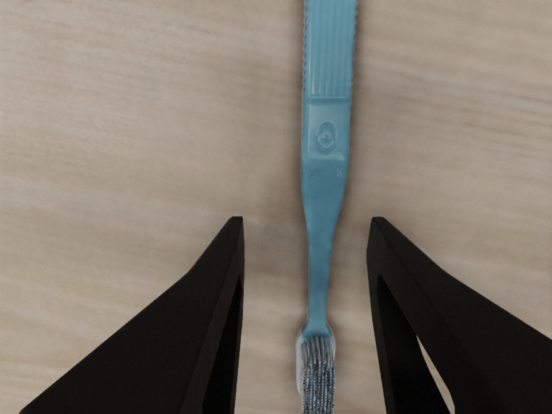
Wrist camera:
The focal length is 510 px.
**Question:** How much does the wrist need to advance for the fingertips to be even with the blue toothbrush?
**Answer:** around 0.017 m

**Question:** distance gripper fingertips→pixel x=277, y=250?
**Answer:** around 0.022 m

**Question:** Along the direction of approach, how far does pixel x=72, y=252 lie ahead of the tips?
**Answer:** around 0.011 m

**Question:** Looking down the gripper's axis, how far ahead of the tips is pixel x=126, y=3?
**Answer:** around 0.027 m

**Question:** Verify: TCP axis passes within 0.017 m of the blue toothbrush.
**Answer:** no

